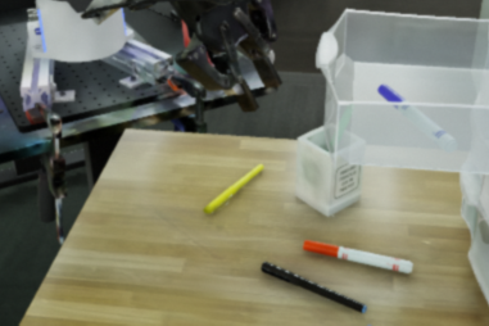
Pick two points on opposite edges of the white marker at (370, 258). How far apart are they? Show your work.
Actual span ≈ 9.3 cm
Edge pixels: (337, 251), (411, 268)
Span in the image = √((411 - 337)² + (268 - 251)²) = 76 px
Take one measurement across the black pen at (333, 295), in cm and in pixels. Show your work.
Actual span ≈ 8.7 cm
Edge pixels: (299, 281), (366, 309)
Span in the image = √((366 - 299)² + (309 - 281)²) = 73 px
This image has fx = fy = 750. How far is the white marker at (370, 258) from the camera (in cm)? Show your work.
Distance from the camera = focal length · actual span / span in the image = 750 · 9.3 / 76 = 91.8 cm
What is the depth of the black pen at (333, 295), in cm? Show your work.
Distance from the camera = focal length · actual span / span in the image = 750 · 8.7 / 73 = 89.4 cm
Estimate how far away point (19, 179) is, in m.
2.34
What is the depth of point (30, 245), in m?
2.16
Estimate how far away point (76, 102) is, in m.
1.28
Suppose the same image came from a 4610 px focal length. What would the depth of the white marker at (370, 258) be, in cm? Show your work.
Distance from the camera = focal length · actual span / span in the image = 4610 · 9.3 / 76 = 564.1 cm
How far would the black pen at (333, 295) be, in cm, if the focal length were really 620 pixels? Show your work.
Distance from the camera = focal length · actual span / span in the image = 620 · 8.7 / 73 = 73.9 cm
